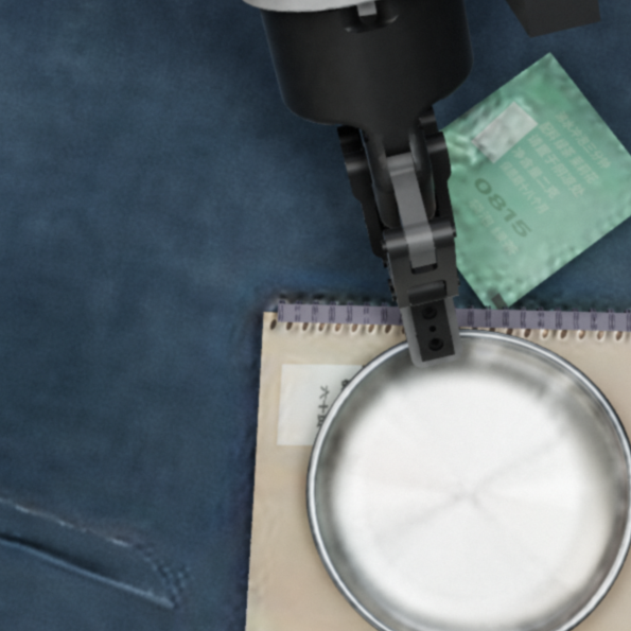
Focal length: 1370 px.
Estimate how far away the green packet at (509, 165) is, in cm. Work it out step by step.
Physical span ~ 8.3 cm
Opposite edges: (468, 110), (576, 255)
Span in the image = sqrt((576 - 468)**2 + (255 - 110)**2) = 181 px
Depth = focal length * physical span / span in the image = 1370 * 8.3 / 181 = 62.8 cm
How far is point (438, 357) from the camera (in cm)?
57.2
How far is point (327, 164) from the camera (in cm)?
63.7
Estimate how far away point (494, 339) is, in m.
0.581
